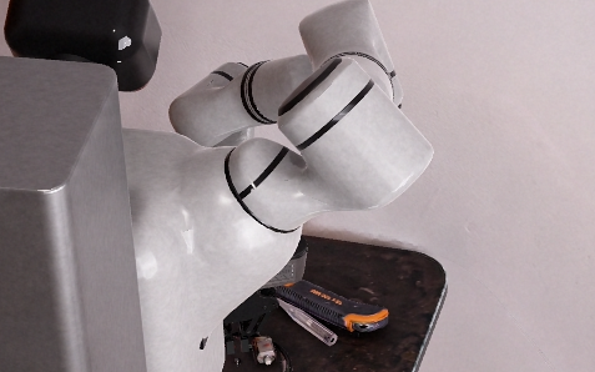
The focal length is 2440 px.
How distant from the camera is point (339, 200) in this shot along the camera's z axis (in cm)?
191.4

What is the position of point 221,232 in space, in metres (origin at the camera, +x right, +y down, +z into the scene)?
(-0.060, 0.037, 1.936)

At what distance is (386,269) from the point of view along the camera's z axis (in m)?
2.699

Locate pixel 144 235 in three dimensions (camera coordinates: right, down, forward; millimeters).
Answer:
(-120, 39, 1912)

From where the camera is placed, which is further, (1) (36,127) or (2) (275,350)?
(2) (275,350)

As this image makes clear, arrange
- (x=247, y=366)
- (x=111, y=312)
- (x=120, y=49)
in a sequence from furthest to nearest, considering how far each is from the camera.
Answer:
(x=247, y=366) > (x=120, y=49) > (x=111, y=312)

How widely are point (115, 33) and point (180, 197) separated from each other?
14.1 centimetres

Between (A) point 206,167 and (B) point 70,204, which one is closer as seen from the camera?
(B) point 70,204

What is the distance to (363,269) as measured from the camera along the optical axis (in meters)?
2.701

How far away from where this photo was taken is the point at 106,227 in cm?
178.5

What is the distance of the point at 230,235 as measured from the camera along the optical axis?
1936 mm

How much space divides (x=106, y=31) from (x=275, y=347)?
0.721 meters

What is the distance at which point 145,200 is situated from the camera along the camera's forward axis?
6.366 feet

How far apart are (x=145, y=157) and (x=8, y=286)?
28.9 cm

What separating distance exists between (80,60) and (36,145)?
26.1cm

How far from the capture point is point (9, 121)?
1734 mm

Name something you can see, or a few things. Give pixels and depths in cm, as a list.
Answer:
- clear tester screwdriver [292, 311]: 262.8 cm

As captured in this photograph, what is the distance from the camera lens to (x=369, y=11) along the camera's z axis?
2140mm
